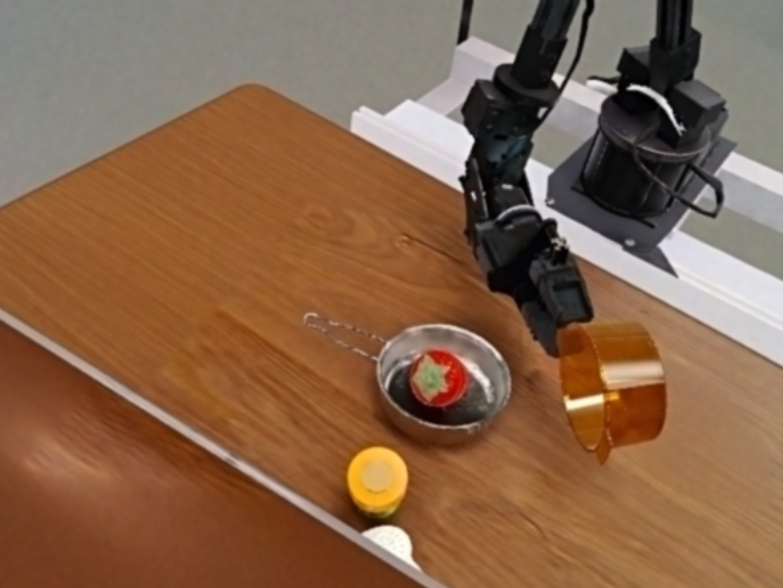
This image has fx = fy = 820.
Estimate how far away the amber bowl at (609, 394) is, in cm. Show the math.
Real size ≈ 7.7 cm
Edges: (605, 322), (621, 446)
Apparent size = √((621 − 605)² + (446 − 322)²) = 125 px
Depth = focal length × real size / apparent size = 820 × 7.7 / 125 = 50.5 cm
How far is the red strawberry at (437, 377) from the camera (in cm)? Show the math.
Real size ≈ 4.0 cm
Edges: (411, 377), (467, 377)
Apparent size = 467 − 411 = 56 px
Depth = focal length × real size / apparent size = 820 × 4.0 / 56 = 58.6 cm
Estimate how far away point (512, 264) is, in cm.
57.5
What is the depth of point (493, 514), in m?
0.545
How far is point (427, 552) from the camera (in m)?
0.519
